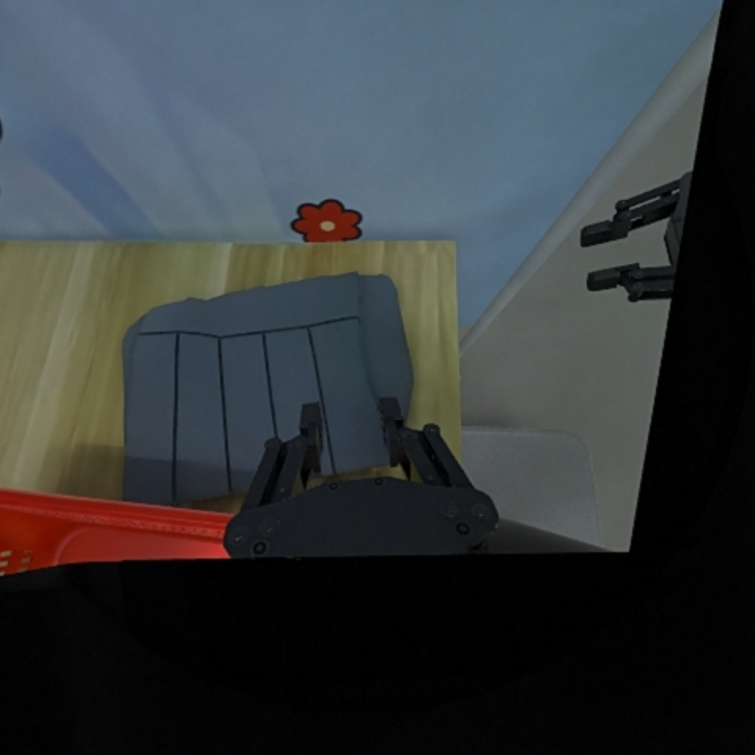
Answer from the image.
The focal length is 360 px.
**Estimate how much forward motion is left before the fingertips draw level with pixel 235,367. Measure in inches. Answer in JSON.**
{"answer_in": 5.6}

**Determine whether pixel 235,367 is positioned to the right of the gripper in the frame. Answer in JSON.**
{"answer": false}

